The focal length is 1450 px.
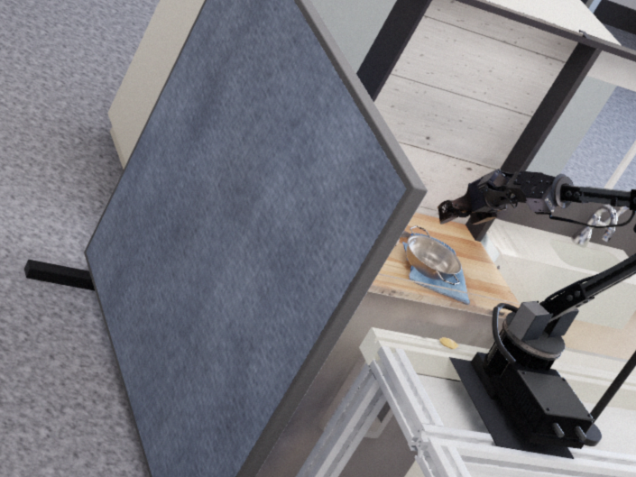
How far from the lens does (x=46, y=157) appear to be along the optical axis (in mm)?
3149

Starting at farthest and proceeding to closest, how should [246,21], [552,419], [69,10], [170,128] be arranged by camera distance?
1. [69,10]
2. [170,128]
3. [246,21]
4. [552,419]

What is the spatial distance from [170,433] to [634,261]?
2.730 ft

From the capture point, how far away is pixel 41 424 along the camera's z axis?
7.988ft

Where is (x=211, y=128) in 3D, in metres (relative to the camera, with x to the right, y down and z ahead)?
(-0.182, -0.188, 2.467)

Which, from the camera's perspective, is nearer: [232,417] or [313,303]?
[313,303]

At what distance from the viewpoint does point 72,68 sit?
355.2 cm

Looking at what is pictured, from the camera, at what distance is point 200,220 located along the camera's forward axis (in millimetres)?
2433

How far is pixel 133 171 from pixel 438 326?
0.71 m

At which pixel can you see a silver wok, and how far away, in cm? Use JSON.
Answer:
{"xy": [434, 254], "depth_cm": 235.6}

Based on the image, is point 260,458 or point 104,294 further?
point 104,294

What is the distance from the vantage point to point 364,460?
8.187 feet

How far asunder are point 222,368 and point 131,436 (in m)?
0.34

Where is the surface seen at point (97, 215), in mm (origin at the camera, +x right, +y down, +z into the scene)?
(-464, -48, 3052)

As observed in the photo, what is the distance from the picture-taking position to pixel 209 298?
234.7 centimetres

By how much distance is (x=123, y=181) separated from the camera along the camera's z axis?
2.76 m

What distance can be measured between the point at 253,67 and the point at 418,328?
505 mm

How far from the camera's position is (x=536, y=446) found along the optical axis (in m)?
2.05
